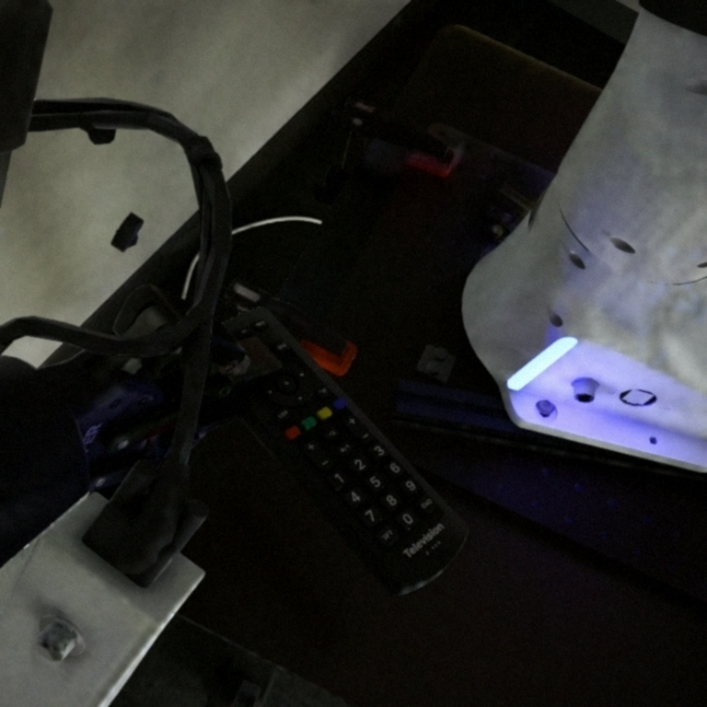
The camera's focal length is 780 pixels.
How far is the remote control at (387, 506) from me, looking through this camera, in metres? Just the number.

0.36

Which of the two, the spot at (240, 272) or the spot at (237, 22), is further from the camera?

spot at (240, 272)

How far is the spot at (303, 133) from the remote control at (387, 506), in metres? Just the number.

1.46

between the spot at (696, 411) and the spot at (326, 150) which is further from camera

spot at (326, 150)

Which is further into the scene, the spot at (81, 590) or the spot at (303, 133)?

spot at (303, 133)

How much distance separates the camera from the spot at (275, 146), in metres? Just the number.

1.61

